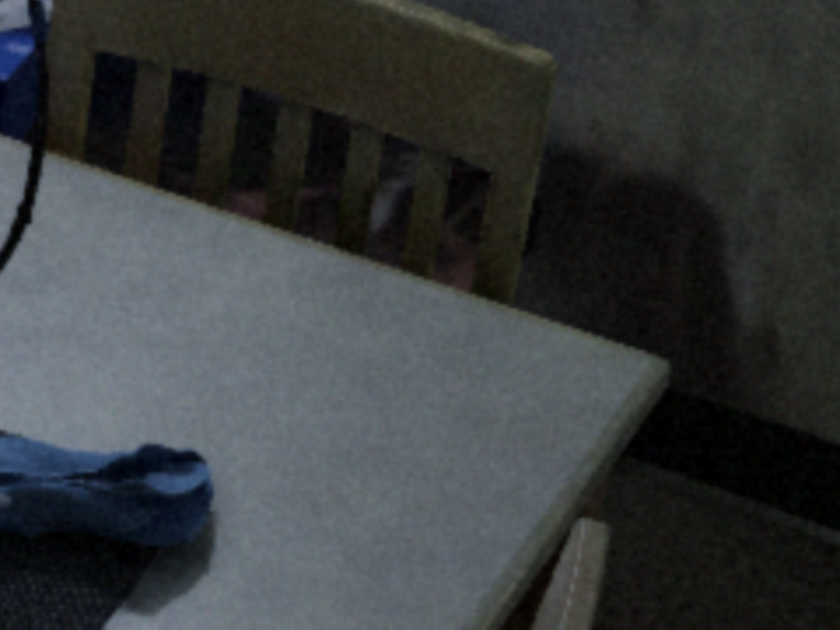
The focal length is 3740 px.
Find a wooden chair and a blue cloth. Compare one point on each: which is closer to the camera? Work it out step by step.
Wooden chair: at (428, 50), depth ≈ 288.9 cm
Blue cloth: at (5, 488), depth ≈ 247.5 cm
Depths: 247.5 < 288.9
Closer to the camera: blue cloth
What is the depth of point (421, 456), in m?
2.640
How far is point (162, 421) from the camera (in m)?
2.628
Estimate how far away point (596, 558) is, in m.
2.372
